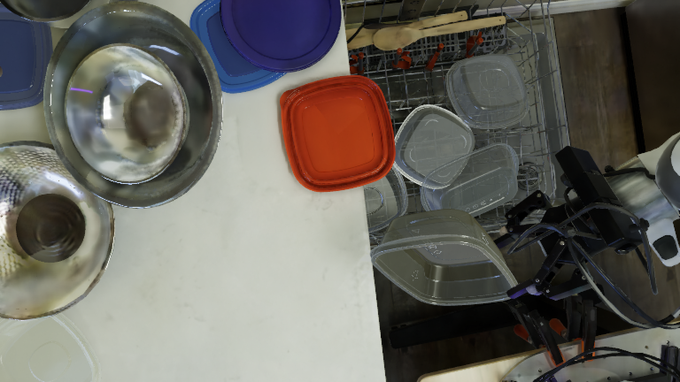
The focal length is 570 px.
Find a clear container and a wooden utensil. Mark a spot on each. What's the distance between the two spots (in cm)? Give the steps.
Clear container: pixel (458, 268), depth ≈ 83.9 cm
Wooden utensil: pixel (386, 40), depth ≈ 127.7 cm
Gap in the image plane ≈ 46.1 cm
Depth gap = 127.7 - 83.9 = 43.8 cm
Total distance = √(gap in the image plane² + depth gap²) = √(46.1² + 43.8²) = 63.6 cm
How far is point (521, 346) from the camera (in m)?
1.818
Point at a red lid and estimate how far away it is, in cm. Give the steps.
Location: (349, 127)
Opposite edges: (327, 78), (349, 189)
Span in pixels = √((349 - 327)² + (189 - 78)²) = 113 px
Real span ≈ 17.8 cm
Depth = focal length × real span / span in pixels = 570 × 17.8 / 113 = 89.8 cm
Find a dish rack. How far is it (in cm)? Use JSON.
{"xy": [397, 115], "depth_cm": 132.7}
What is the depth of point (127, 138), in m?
0.868
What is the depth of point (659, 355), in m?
1.034
